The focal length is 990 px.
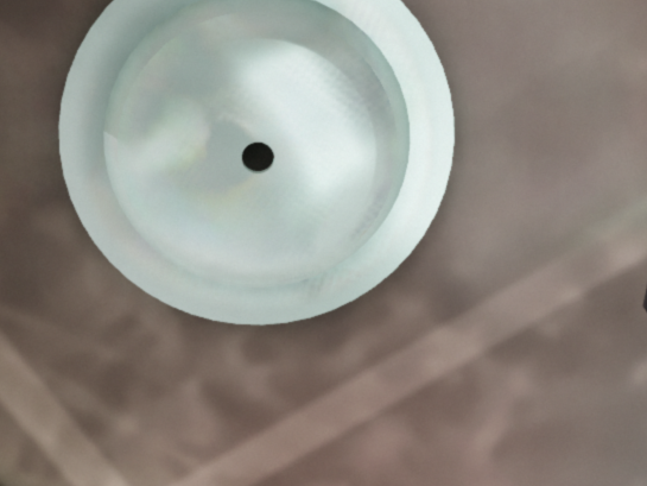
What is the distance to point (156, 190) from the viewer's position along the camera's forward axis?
0.401ft

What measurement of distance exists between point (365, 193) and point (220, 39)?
0.085 feet

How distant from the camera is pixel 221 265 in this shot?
0.416ft

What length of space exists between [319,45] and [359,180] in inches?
0.68

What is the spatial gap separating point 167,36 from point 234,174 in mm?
18

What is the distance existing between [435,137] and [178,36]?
0.115 feet

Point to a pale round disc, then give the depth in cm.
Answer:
(138,162), 12.1 cm

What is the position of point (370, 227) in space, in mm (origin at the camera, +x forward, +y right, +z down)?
(129, 6, -2)

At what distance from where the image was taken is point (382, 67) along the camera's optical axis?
123 millimetres

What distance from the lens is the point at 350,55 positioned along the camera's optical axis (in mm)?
119

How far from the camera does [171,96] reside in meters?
0.12

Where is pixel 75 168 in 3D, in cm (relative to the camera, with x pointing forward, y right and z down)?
(12.6, -3.2, -1.0)

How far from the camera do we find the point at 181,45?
11.7cm

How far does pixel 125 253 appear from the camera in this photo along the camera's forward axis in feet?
0.43

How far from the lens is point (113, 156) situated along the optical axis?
12.3 cm
